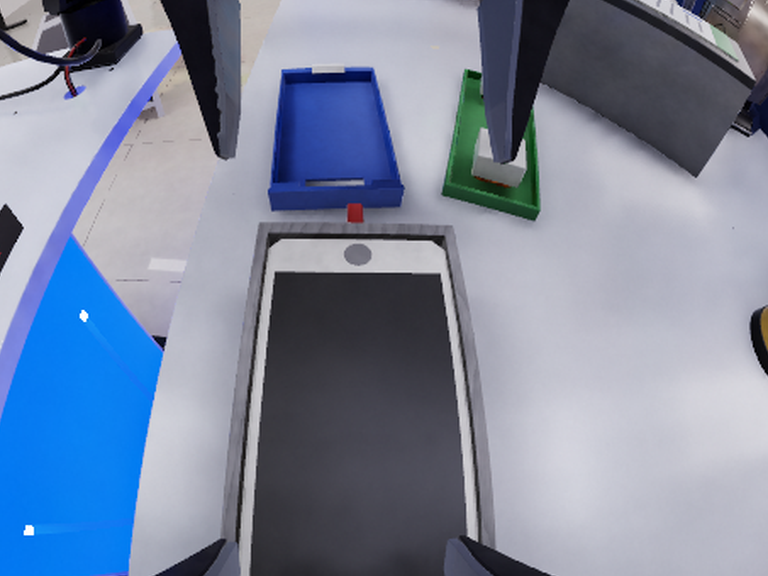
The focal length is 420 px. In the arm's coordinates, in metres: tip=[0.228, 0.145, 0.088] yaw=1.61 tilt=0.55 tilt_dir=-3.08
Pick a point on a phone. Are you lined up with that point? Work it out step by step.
Phone: at (356, 314)
Where the gripper would land: (344, 559)
Gap right in the image ~ 0.005 m
Gap up in the image ~ 0.067 m
Image right, in the arm's axes = (cos(yaw), sin(yaw)) = (cos(1.61), sin(1.61)) = (-0.039, 0.999)
Image up, in the arm's axes = (-sin(yaw), cos(yaw)) = (-0.999, -0.039)
Move = gap right * image right + gap up * image up = 0.005 * (-0.039, 0.999) + 0.067 * (-0.999, -0.039) = (-0.067, 0.002) m
Target = tip + move = (0.228, 0.145) + (-0.067, 0.002) = (0.161, 0.147) m
Distance to move = sqrt((-0.067)**2 + 0.002**2) = 0.067 m
Lined up (within 0.02 m)? 0.067 >= 0.02, so no
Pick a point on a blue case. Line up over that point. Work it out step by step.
Blue case: at (333, 143)
Where the gripper would land: (344, 559)
Gap right in the image ~ -0.002 m
Gap up in the image ~ 0.197 m
Image right, in the arm's axes = (cos(yaw), sin(yaw)) = (cos(1.61), sin(1.61)) = (-0.039, 0.999)
Image up, in the arm's axes = (-sin(yaw), cos(yaw)) = (-0.999, -0.039)
Move = gap right * image right + gap up * image up = -0.002 * (-0.039, 0.999) + 0.197 * (-0.999, -0.039) = (-0.197, -0.010) m
Target = tip + move = (0.228, 0.145) + (-0.197, -0.010) = (0.031, 0.135) m
Distance to move = sqrt((-0.197)**2 + (-0.010)**2) = 0.197 m
Lined up before the move (within 0.02 m)? 0.197 >= 0.02, so no
